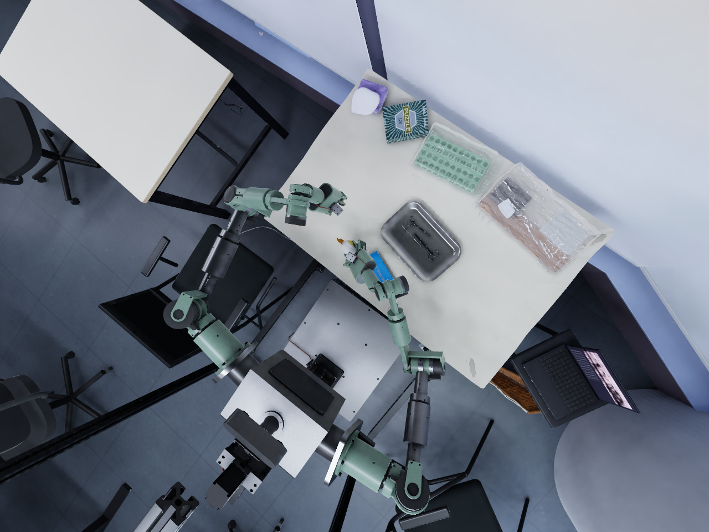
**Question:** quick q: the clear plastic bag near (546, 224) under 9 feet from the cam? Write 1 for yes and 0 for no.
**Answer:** 1

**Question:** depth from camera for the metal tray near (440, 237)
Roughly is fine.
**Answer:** It's about 5 feet away.

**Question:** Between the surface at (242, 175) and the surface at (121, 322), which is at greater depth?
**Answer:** It would be the surface at (242, 175).

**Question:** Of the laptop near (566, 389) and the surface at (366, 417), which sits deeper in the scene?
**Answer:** The surface at (366, 417).

